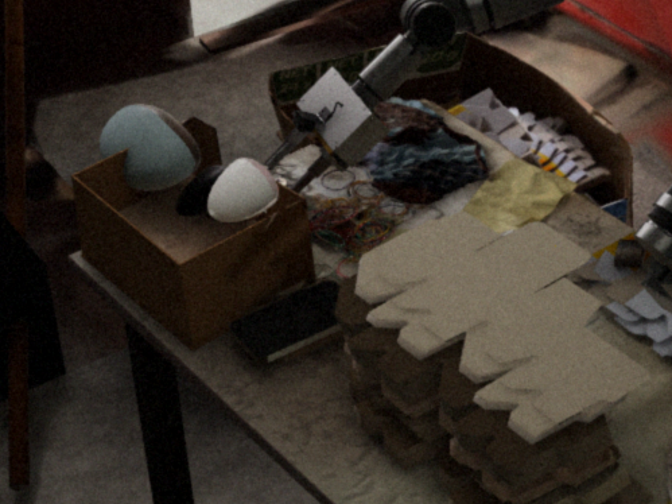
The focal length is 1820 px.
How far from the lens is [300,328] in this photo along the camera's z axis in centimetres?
224.7

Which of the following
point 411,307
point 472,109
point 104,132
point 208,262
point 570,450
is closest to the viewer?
point 570,450

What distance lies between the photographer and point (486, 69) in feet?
10.760

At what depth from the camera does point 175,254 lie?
92.48 inches

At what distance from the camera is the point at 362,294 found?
2.113m

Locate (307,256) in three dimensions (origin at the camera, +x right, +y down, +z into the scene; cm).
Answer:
(-3.6, 0.6, 233.2)

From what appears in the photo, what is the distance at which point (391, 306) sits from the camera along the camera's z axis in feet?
6.845

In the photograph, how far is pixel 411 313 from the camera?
207.5 cm

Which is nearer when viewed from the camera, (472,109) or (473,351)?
(473,351)

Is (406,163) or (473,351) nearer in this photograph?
(473,351)

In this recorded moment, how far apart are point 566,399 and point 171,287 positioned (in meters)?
0.549

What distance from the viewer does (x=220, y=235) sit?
2376 millimetres

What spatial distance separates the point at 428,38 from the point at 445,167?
187mm

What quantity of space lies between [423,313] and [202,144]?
1.709 ft

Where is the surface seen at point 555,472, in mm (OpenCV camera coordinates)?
(234, 234, 1934)

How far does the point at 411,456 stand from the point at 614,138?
1.100 metres

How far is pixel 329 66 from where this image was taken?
321.3 cm
